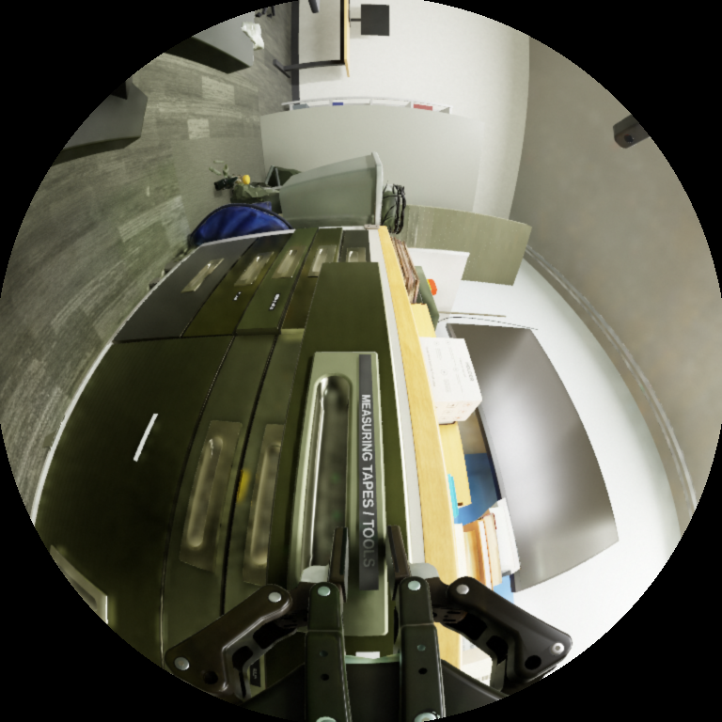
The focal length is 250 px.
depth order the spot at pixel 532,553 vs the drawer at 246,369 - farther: The spot at pixel 532,553.
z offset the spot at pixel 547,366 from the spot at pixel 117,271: 27.0 inches.
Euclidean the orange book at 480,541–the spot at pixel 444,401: 12.0 inches.
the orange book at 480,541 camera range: 14.3 inches.
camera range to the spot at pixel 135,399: 12.9 inches.
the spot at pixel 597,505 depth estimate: 25.7 inches.
